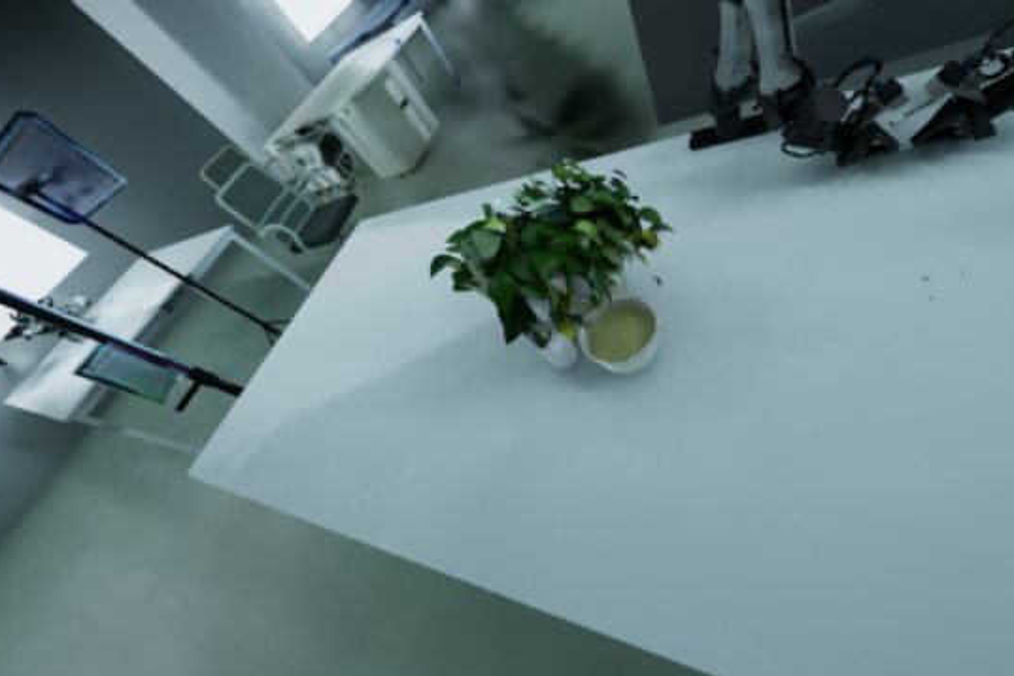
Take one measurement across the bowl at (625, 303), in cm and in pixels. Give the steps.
Real size: about 16.5 cm
Opposite edges: (619, 296), (619, 373)
Size in the image = 373 - 296 = 77 px
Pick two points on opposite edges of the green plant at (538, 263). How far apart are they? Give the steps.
Real size: about 30.3 cm
Opposite edges: (497, 311), (615, 177)
Size in the image = sqrt((615 - 497)^2 + (311 - 177)^2) = 179 px
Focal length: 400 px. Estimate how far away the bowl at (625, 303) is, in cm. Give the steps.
Distance = focal length * real size / size in the image = 400 * 16.5 / 77 = 85.7 cm
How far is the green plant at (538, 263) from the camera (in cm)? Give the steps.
Distance = focal length * real size / size in the image = 400 * 30.3 / 179 = 67.7 cm
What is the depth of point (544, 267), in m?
0.66
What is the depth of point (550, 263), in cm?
66.1
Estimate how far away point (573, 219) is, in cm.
67.2
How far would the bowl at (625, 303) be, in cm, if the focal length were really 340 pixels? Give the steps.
Distance = focal length * real size / size in the image = 340 * 16.5 / 77 = 72.9 cm
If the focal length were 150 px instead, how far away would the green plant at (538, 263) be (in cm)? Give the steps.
Distance = focal length * real size / size in the image = 150 * 30.3 / 179 = 25.4 cm
